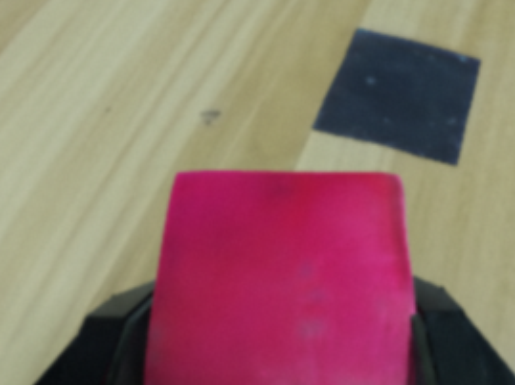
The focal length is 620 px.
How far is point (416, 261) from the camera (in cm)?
17.6
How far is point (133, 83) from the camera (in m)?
0.216
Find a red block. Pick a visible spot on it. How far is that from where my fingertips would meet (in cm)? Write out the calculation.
Where the fingertips would meet: pixel (293, 285), depth ≈ 11.6 cm
Red block: pixel (240, 336), depth ≈ 8.6 cm
Ahead = object depth − fingertip depth = 8.6 − 11.6 = -3.0 cm
Right of the fingertips ≈ -0.6 cm
Down from the fingertips ≈ 0.3 cm
Total distance = √(ahead² + right² + down²) = √((-3.0)² + (-0.6)² + 0.3²) = 3.1 cm
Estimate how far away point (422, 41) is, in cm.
23.0
